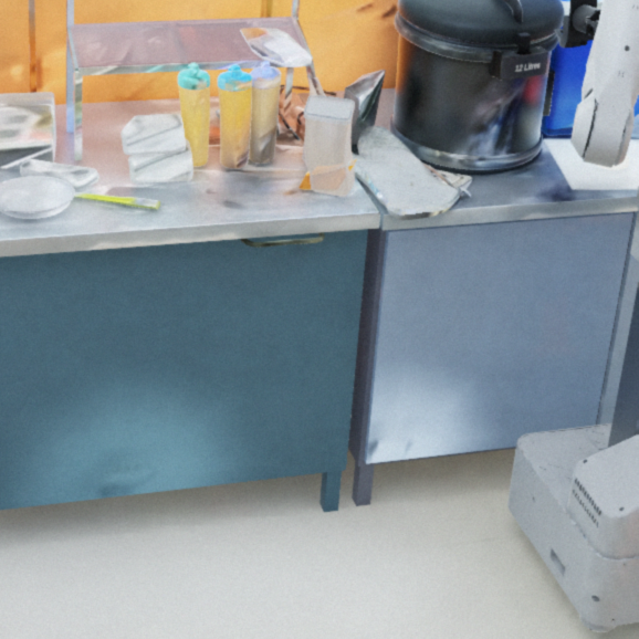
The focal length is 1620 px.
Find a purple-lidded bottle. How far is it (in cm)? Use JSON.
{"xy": [268, 83], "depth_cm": 366.9}
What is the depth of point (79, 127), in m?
3.689
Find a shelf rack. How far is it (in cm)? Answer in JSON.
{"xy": [224, 35], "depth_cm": 379.1}
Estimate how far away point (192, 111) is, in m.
3.662
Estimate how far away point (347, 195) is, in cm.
365.5
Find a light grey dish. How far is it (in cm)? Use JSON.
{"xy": [17, 195], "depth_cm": 354.9}
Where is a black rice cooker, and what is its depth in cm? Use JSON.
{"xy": [467, 122], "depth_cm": 374.0}
